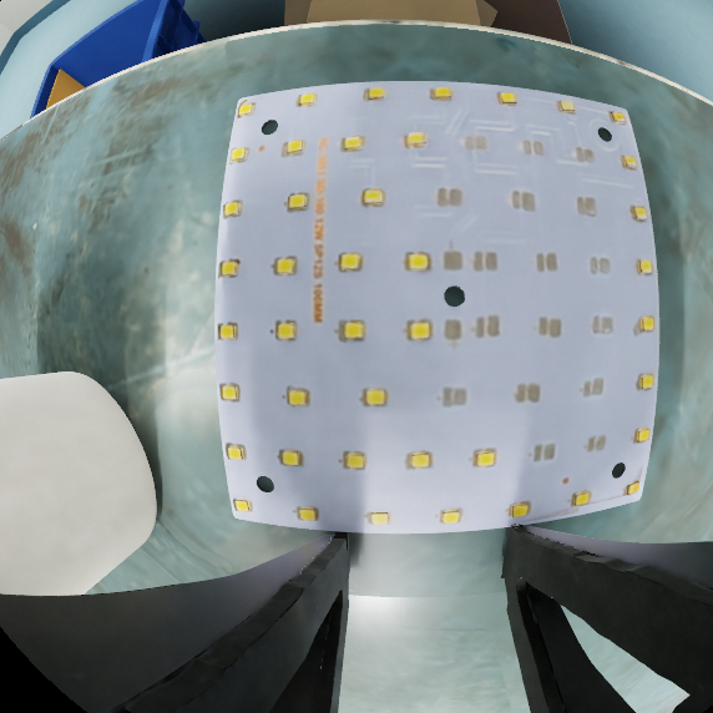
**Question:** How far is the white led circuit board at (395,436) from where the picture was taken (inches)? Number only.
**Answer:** 2.6

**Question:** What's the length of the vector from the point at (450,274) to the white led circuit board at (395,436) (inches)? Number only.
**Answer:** 1.3

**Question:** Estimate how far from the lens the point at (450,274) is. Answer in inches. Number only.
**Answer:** 2.5

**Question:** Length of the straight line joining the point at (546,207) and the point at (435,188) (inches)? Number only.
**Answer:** 0.9

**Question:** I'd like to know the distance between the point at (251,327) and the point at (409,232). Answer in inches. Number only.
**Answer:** 1.4

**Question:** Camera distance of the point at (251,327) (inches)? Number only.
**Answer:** 2.7

